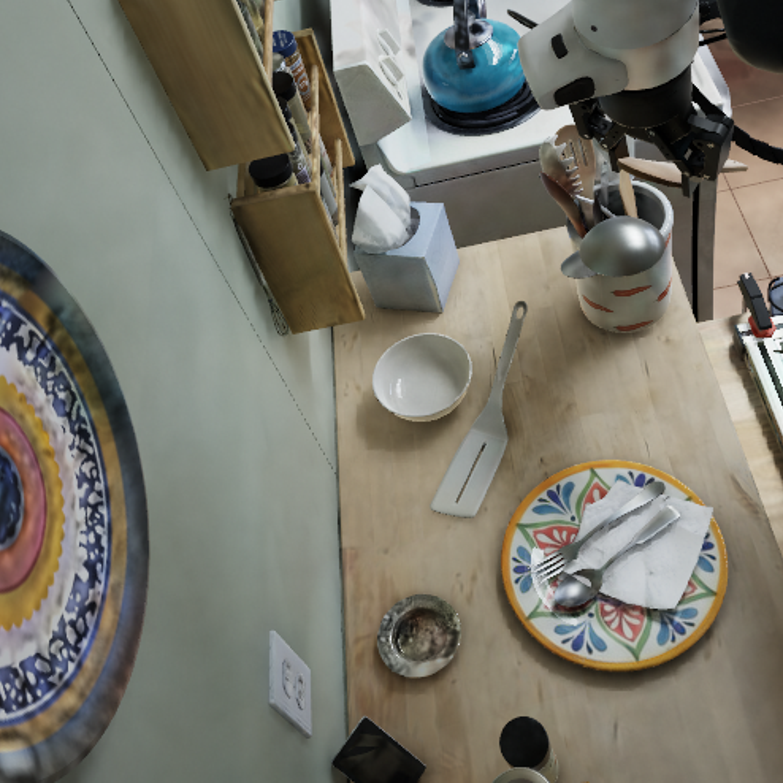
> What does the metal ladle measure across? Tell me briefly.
Something like 9.6cm.
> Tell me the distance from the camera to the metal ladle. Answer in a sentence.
The metal ladle sits about 102.6cm away.
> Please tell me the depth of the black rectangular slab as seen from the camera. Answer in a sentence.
The black rectangular slab sits about 97.2cm away.
